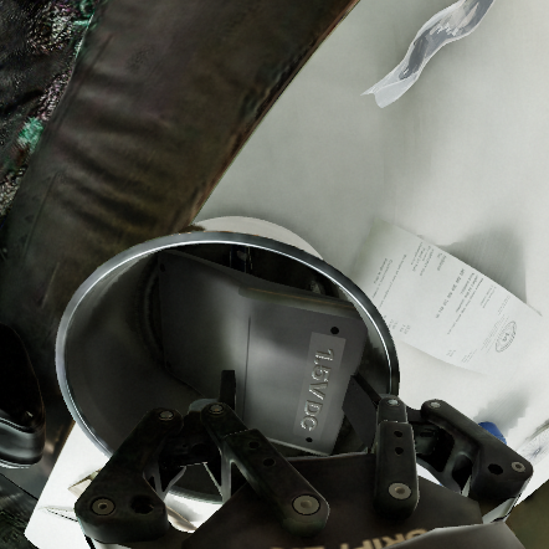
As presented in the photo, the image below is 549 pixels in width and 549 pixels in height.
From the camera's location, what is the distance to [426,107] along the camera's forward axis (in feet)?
0.621

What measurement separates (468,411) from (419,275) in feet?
0.605

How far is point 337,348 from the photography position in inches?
5.86

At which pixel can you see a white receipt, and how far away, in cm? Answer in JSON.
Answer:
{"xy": [492, 342], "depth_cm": 24.1}

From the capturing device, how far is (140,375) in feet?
0.695

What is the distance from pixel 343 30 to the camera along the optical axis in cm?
17.1

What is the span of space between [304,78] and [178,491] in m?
0.279

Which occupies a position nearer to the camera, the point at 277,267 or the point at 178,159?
the point at 277,267

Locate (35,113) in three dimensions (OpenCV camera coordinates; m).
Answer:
(-0.339, -0.253, 0.334)

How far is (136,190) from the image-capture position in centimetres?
40.3

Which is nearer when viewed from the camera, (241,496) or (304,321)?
(241,496)

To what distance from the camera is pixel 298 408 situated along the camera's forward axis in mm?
165

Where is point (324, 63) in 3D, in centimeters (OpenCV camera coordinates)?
(3.8, -14.0, 18.0)

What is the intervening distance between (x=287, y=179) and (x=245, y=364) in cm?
12.1

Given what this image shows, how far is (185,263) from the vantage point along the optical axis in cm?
19.4

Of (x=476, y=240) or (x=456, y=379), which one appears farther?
(x=456, y=379)

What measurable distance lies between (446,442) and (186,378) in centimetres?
18.1

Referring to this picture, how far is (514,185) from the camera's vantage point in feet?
0.677
